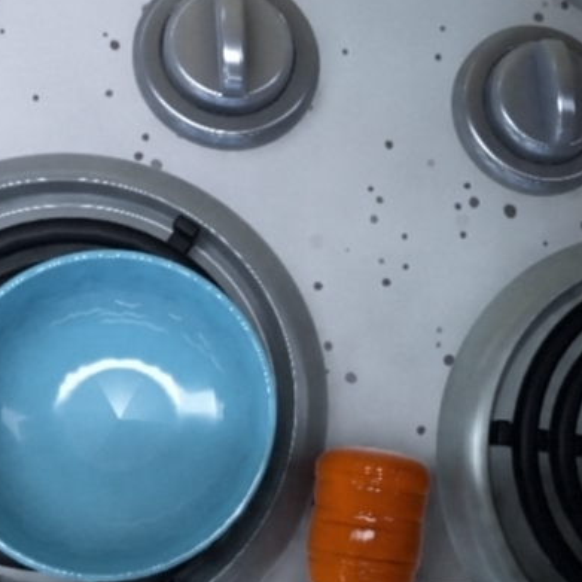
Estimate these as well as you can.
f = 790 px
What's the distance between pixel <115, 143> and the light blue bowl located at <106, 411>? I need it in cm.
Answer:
8.1 centimeters.
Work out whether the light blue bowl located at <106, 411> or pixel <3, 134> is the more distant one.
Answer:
Pixel <3, 134>.
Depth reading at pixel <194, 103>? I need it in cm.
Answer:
23.2 centimeters.
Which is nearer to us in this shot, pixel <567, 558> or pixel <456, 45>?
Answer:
Pixel <567, 558>.
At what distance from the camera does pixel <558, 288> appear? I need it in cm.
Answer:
22.8 centimeters.
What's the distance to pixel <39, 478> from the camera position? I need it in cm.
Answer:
18.7 centimeters.
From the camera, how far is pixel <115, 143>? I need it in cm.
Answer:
23.2 centimeters.
